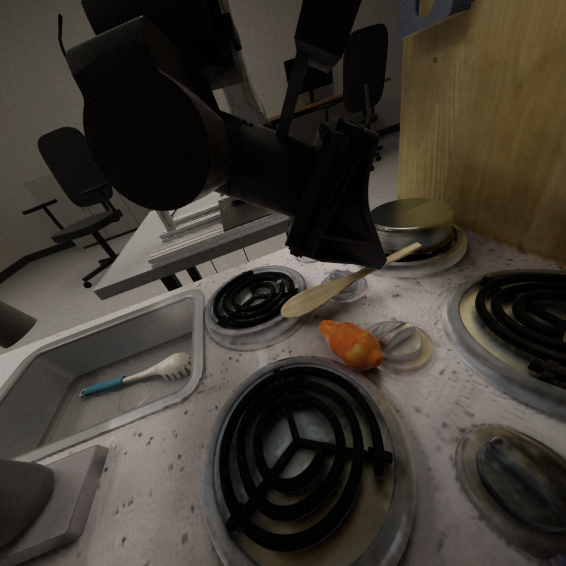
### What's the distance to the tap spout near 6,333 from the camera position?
11.5 cm, roughly.

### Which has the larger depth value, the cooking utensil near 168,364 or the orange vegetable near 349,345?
The more distant is the cooking utensil.

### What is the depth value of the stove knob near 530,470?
10.9 cm or so.

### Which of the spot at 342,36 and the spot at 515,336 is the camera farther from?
Probably the spot at 515,336.

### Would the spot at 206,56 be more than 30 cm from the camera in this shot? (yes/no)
no

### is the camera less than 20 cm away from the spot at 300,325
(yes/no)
no

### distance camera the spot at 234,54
It's 15.7 cm away.

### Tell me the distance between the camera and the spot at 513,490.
About 11.2 cm.

